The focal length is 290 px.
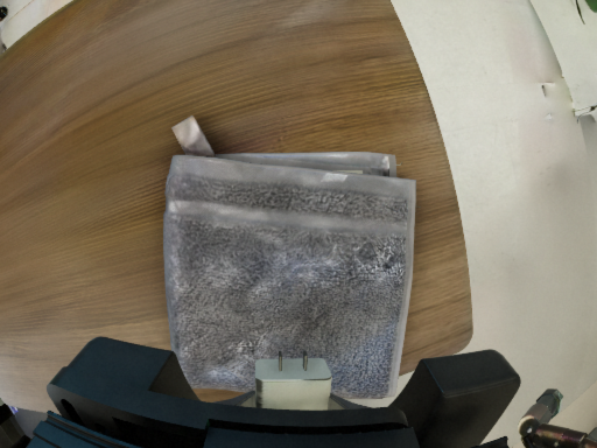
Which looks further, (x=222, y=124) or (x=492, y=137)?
(x=492, y=137)

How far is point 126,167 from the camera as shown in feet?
0.647

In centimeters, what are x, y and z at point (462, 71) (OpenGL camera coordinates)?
(63.6, 59.0, -89.5)

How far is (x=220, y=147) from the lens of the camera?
0.655 feet

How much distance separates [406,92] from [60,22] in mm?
356

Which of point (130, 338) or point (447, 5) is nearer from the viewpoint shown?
point (130, 338)

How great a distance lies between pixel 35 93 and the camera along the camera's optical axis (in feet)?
0.608

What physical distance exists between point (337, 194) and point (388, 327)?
0.101 metres

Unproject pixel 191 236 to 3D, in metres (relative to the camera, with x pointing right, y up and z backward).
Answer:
(-0.069, -0.008, -0.179)

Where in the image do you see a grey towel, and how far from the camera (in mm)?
(351,226), 189 mm

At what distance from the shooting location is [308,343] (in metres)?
0.195

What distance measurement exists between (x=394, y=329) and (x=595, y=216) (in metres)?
1.725

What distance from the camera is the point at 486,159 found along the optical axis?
36.46 inches

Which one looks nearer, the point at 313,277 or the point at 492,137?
the point at 313,277

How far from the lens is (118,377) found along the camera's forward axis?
0.037 m

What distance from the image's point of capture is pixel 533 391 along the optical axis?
104.4cm

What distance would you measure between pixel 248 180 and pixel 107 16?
8.89 inches

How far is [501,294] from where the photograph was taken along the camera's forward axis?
0.975 m
